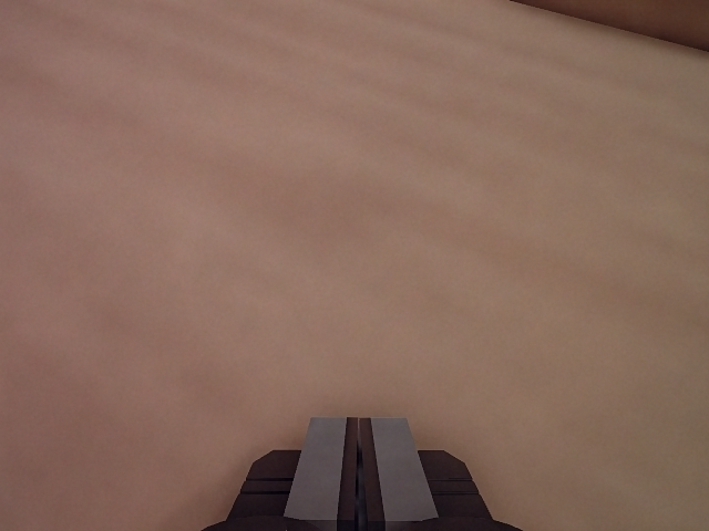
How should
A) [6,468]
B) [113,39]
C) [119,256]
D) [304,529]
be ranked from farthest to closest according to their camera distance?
[113,39], [119,256], [6,468], [304,529]

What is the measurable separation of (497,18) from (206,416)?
0.13 meters

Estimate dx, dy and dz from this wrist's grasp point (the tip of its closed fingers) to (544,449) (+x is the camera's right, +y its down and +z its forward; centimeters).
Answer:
(3.0, -0.3, 1.6)

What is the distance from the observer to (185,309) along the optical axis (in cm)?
13.6

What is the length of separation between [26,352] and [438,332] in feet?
0.26

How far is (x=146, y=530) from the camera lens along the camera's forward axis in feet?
0.36

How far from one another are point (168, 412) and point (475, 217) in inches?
2.82

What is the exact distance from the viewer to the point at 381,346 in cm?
12.5

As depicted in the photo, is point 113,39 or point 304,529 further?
point 113,39

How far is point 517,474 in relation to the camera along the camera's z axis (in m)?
0.11

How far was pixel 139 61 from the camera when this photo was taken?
195mm

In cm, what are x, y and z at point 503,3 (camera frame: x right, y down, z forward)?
(4.2, -7.3, 19.2)

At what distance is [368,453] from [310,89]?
0.12m

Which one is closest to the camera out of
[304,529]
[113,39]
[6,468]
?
[304,529]

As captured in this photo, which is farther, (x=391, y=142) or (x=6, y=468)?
(x=391, y=142)

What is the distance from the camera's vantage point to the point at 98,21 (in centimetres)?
21.2

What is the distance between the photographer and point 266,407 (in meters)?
0.12

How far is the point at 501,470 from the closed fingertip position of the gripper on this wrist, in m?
0.03

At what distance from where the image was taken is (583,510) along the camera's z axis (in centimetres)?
10.3

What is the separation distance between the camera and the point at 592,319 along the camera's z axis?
124 millimetres

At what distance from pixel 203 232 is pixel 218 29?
3.20 inches

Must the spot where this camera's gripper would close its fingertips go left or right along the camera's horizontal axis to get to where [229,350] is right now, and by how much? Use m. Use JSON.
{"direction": "left", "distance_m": 0.024}

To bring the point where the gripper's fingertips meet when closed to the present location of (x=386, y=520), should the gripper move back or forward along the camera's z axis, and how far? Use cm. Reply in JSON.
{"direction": "back", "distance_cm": 3.0}

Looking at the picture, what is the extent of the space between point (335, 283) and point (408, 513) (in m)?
0.07

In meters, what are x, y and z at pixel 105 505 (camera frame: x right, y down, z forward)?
(-0.041, 0.039, 0.112)

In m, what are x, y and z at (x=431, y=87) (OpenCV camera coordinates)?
(0.019, -0.045, 0.172)

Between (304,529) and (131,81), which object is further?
(131,81)
